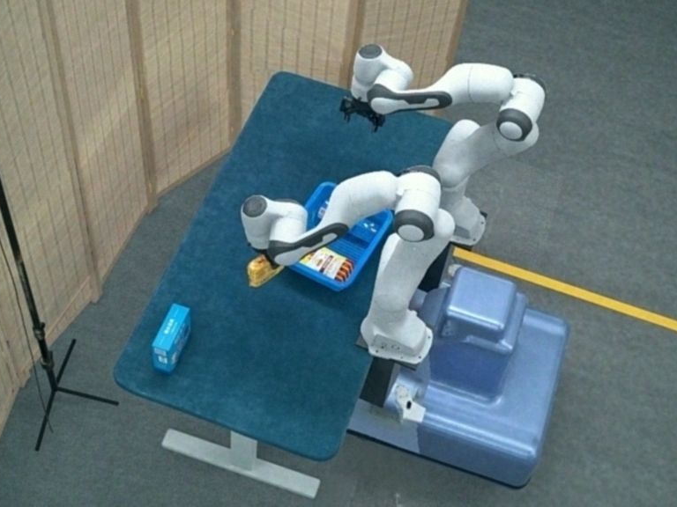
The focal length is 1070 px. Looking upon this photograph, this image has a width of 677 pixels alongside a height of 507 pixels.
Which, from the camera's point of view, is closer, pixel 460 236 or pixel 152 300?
pixel 152 300

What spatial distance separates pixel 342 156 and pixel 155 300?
854mm

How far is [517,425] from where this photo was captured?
3.591 metres

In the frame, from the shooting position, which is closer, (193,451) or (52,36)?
(52,36)

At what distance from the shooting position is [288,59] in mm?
4089

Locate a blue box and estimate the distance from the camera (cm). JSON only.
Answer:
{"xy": [179, 329], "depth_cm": 312.7}

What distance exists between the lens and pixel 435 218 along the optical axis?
276.6cm

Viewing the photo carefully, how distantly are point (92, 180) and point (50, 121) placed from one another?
0.472 m

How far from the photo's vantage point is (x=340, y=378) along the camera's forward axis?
3236 mm

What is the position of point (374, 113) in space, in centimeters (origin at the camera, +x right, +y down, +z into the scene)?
(11.2, -43.9, 334.9)

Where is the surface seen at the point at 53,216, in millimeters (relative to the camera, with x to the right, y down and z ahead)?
(-938, -123, 3560)

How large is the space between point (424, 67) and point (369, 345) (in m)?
1.267

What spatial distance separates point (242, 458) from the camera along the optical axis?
3724 millimetres

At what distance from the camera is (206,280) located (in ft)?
11.149

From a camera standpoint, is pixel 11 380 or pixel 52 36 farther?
pixel 11 380

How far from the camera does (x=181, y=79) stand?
4021mm

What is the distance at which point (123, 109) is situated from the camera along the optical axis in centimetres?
378.7

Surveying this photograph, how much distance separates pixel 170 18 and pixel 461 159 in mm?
1202
